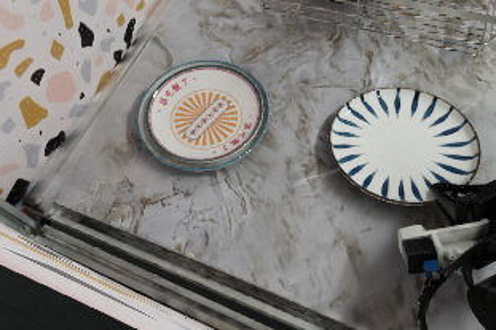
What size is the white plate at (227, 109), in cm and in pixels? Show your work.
True size ≈ 18.2 cm
Edges: (145, 113), (263, 113)
Size in the image = 263 − 145 = 118 px
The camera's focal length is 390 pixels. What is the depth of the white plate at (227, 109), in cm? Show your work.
Depth = focal length × true size / size in the image = 390 × 18.2 / 118 = 60.2 cm
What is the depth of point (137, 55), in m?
0.709
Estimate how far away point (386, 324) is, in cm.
48.3
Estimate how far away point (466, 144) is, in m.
0.556
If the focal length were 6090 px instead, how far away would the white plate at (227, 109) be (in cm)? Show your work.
Depth = focal length × true size / size in the image = 6090 × 18.2 / 118 = 939.3 cm
